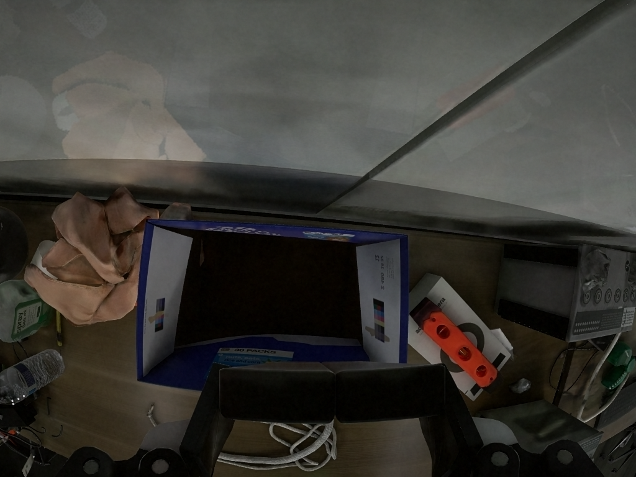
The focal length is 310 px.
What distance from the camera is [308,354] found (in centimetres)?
30.7

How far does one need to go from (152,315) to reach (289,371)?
0.802 ft

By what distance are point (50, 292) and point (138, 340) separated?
223 mm

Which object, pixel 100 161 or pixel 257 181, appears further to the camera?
pixel 257 181

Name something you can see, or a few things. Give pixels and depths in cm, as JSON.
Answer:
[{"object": "clear water bottle", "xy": [46, 366], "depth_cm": 38.8}, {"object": "pink cloth", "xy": [100, 256], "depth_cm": 36.6}]

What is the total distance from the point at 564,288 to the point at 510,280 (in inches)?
5.27

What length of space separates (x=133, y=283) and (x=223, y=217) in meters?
0.18

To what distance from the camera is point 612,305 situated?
1.088ft

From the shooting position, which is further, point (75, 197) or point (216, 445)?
point (75, 197)

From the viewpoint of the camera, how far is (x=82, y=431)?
44.7 centimetres

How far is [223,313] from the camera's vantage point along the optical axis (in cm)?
47.4

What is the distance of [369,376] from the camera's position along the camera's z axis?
7.8 cm

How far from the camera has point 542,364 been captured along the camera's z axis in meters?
0.54

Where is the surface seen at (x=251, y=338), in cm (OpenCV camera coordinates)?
(-7.4, 11.0, 32.5)

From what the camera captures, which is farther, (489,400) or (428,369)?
(489,400)

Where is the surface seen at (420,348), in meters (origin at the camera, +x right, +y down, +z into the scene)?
(0.161, 0.174, 0.450)

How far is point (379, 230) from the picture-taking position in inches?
19.75

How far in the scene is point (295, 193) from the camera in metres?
0.42
